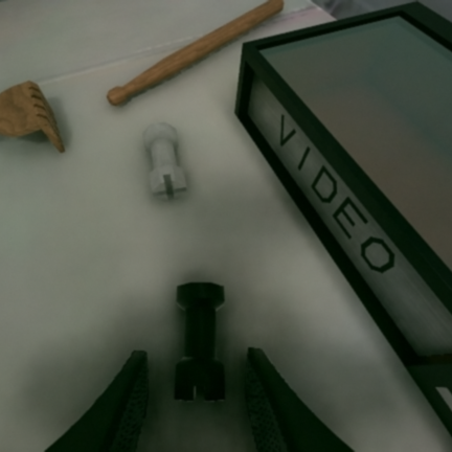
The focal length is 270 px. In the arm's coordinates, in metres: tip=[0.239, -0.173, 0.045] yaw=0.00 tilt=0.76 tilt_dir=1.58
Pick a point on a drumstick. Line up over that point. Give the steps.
Drumstick: pixel (231, 28)
Where the gripper would land: (198, 367)
Offset right in the image ~ 0.028 m
Offset up in the image ~ 0.264 m
Image right, in the arm's axes = (cos(yaw), sin(yaw)) = (cos(0.00), sin(0.00)) = (1.000, 0.000)
Image up, in the arm's axes = (-sin(yaw), cos(yaw)) = (0.000, 1.000)
Move = offset right * image right + offset up * image up = 0.028 * (1.000, 0.000) + 0.264 * (0.000, 1.000) = (0.028, 0.264) m
Goal = tip + move = (0.239, -0.173) + (0.028, 0.264) = (0.267, 0.091) m
Length of the move = sqrt(0.028**2 + 0.264**2) = 0.265 m
Lined up already (within 0.02 m)? 0.265 >= 0.02, so no
